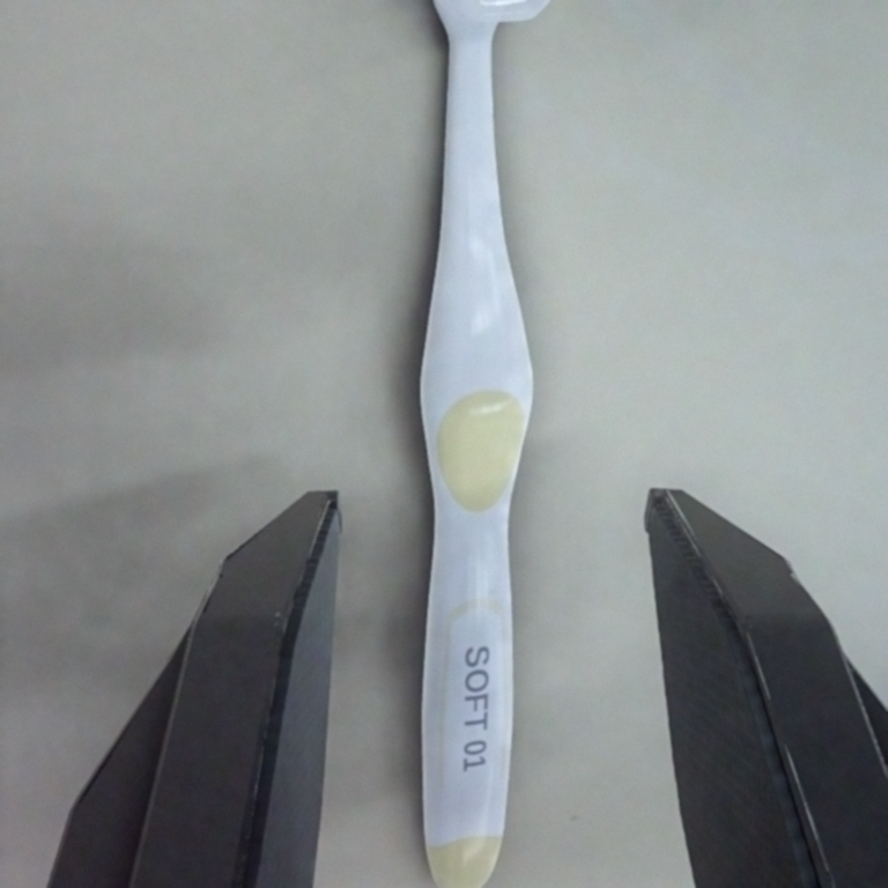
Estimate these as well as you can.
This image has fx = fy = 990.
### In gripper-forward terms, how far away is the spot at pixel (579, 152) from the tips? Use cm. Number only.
3.2

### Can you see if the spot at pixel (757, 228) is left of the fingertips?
No.

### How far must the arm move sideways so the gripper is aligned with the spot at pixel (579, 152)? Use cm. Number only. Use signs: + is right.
1.0

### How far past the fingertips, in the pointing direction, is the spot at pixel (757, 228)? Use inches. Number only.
1.3

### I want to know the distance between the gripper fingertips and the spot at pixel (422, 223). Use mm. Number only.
35

